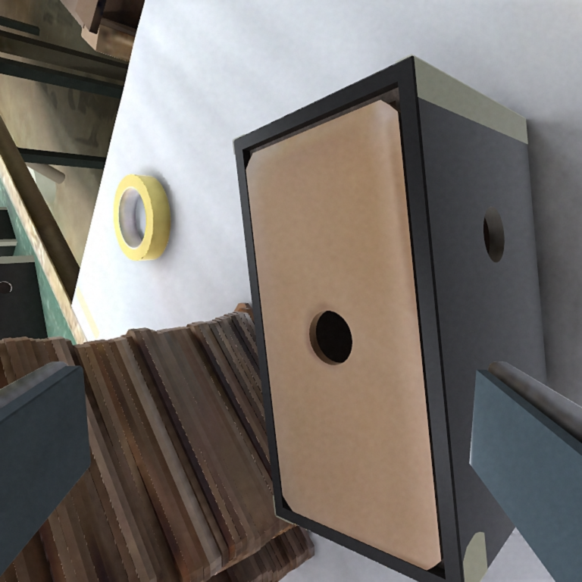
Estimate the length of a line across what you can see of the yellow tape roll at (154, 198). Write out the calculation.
Real size: about 10.6 cm
Edges: (142, 175), (142, 260)
Apparent size = 260 - 175 = 85 px
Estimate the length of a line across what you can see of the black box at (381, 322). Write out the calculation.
Real size: about 16.2 cm
Edges: (255, 333), (540, 309)
Apparent size = sqrt((540 - 255)^2 + (333 - 309)^2) = 286 px
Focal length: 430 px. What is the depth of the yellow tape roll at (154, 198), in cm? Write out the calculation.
Distance from the camera = focal length * real size / apparent size = 430 * 10.6 / 85 = 53.6 cm
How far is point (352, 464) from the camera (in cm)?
20.1
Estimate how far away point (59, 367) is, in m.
0.083
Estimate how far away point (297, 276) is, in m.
0.213
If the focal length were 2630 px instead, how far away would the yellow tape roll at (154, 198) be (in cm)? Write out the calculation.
Distance from the camera = focal length * real size / apparent size = 2630 * 10.6 / 85 = 328.0 cm
